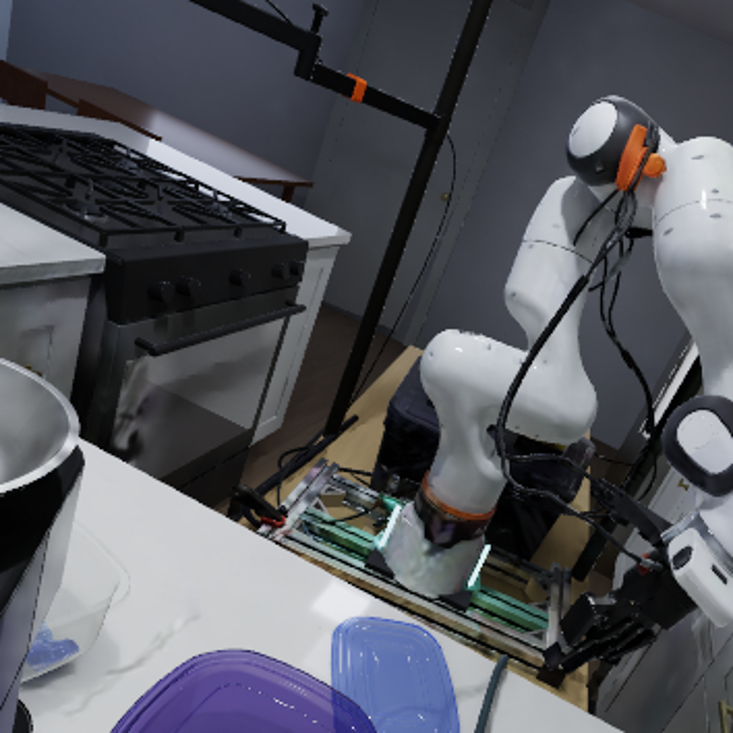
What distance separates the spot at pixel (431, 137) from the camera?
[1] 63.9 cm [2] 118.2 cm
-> [2] 118.2 cm
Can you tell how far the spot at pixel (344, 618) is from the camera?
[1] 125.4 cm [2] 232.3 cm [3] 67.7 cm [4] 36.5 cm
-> [3] 67.7 cm
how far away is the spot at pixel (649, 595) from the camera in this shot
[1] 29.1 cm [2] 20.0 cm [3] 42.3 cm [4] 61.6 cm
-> [4] 61.6 cm
